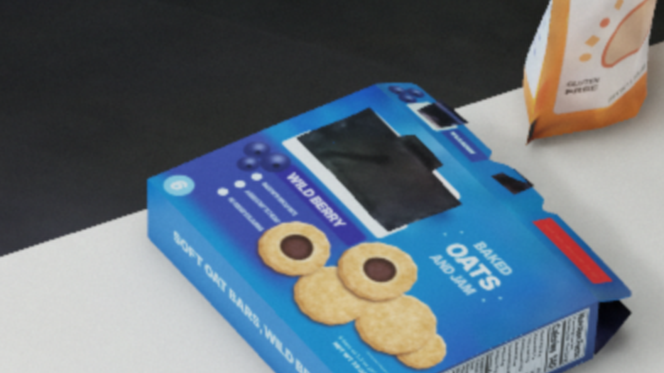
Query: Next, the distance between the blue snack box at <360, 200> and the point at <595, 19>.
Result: 17 cm
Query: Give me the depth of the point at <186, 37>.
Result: 257 cm
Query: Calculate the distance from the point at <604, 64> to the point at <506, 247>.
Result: 15 cm
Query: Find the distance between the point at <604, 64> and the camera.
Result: 210 cm
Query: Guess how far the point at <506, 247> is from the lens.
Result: 200 cm
